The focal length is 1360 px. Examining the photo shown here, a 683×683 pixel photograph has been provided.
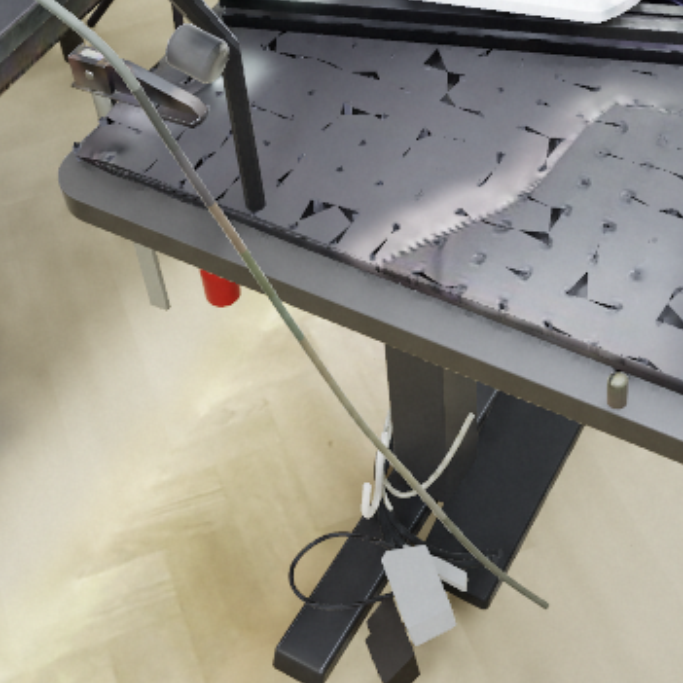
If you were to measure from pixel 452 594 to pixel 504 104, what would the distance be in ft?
2.519

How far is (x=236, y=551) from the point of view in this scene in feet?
5.311

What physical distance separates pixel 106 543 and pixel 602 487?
1.963 feet

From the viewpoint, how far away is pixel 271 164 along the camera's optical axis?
916 millimetres

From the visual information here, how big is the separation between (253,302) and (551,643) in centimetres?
63.6

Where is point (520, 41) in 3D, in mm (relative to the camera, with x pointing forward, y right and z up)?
(963, 128, 215)

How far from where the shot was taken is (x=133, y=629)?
5.130 feet

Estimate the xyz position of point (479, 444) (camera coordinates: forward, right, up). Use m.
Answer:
(1.659, 0.168, -0.125)

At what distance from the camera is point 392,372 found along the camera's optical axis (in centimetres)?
146.3

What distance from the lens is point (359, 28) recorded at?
0.988 meters

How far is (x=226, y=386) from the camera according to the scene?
1782 mm

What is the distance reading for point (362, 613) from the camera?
153.2cm

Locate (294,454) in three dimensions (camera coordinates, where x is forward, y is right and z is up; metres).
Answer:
(1.703, -0.058, -0.140)

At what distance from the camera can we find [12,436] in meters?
1.756

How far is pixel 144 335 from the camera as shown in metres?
1.850

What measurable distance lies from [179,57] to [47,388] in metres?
1.239

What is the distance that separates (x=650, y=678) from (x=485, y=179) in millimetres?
774

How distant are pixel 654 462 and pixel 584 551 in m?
0.156
